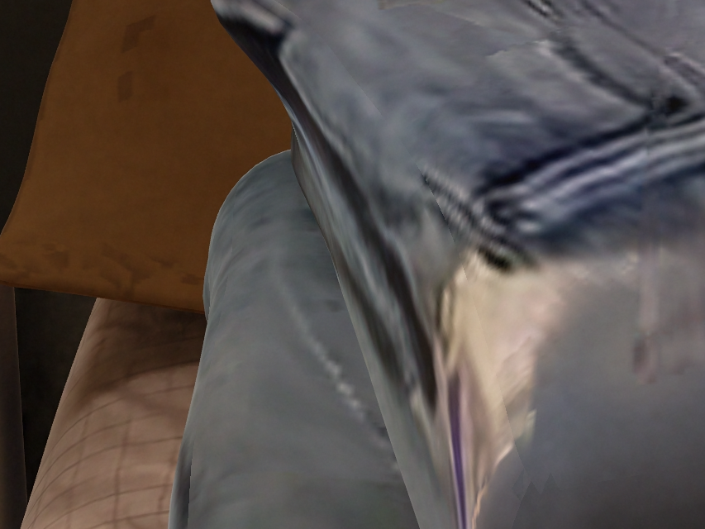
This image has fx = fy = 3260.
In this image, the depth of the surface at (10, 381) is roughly 124.2 cm.
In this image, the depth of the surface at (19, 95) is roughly 129.9 cm.
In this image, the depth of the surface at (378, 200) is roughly 62.0 cm.
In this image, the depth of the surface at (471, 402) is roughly 54.5 cm.
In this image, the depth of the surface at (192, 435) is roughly 65.4 cm.
